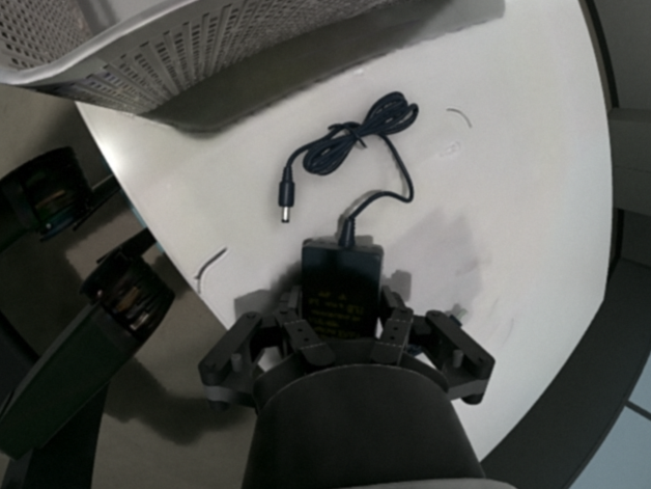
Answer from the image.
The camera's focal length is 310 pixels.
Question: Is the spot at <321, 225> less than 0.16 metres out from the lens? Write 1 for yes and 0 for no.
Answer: 0

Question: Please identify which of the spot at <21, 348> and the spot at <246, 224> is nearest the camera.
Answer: The spot at <246, 224>.

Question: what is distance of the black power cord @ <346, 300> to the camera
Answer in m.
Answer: Approximately 0.194 metres.

